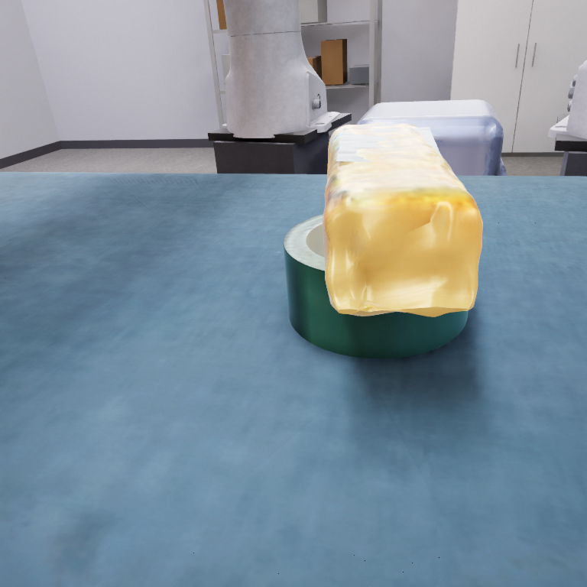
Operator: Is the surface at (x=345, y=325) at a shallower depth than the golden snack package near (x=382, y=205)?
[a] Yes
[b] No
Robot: b
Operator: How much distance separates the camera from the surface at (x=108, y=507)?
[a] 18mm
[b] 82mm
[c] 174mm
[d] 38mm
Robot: c
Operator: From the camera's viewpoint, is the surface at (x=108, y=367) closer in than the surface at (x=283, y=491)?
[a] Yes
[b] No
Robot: b
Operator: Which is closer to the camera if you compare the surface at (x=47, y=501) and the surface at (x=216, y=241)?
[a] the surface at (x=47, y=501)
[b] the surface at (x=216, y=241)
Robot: a
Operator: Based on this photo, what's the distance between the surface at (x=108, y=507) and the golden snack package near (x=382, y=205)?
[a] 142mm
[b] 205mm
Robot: a
